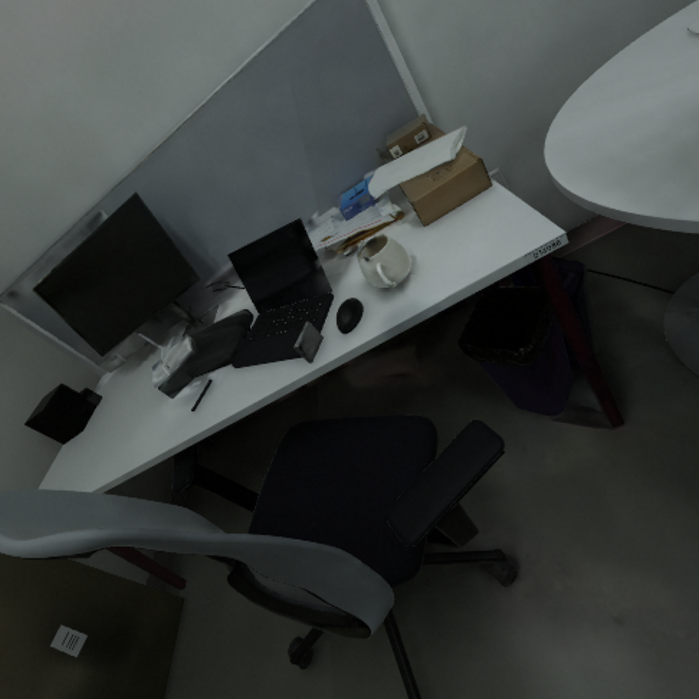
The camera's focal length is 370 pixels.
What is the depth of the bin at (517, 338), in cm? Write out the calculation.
Actual span: about 42.4 cm
Opposite edges: (478, 297), (570, 391)
Span in the image = sqrt((570 - 478)^2 + (391 - 297)^2) = 132 px
Distance from the camera = focal length * actual span / span in the image = 370 * 42.4 / 132 = 118.8 cm
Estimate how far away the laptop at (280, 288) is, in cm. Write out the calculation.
Actual span: about 36.1 cm
Opposite edges: (278, 228), (283, 360)
Span in the image = sqrt((283 - 278)^2 + (360 - 228)^2) = 132 px
Distance from the camera = focal length * actual span / span in the image = 370 * 36.1 / 132 = 101.2 cm
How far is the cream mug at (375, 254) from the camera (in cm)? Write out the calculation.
Actual span: about 13.6 cm
Opposite edges: (361, 240), (401, 280)
Span in the image = sqrt((401 - 361)^2 + (280 - 240)^2) = 57 px
Distance from the camera = focal length * actual span / span in the image = 370 * 13.6 / 57 = 88.3 cm
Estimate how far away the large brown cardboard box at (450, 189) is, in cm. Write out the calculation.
Actual span: about 11.8 cm
Opposite edges: (437, 167), (460, 205)
Span in the image = sqrt((460 - 437)^2 + (205 - 167)^2) = 44 px
Distance from the camera = focal length * actual span / span in the image = 370 * 11.8 / 44 = 99.2 cm
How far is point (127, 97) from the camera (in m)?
1.194
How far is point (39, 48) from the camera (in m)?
1.112
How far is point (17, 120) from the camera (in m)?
1.225
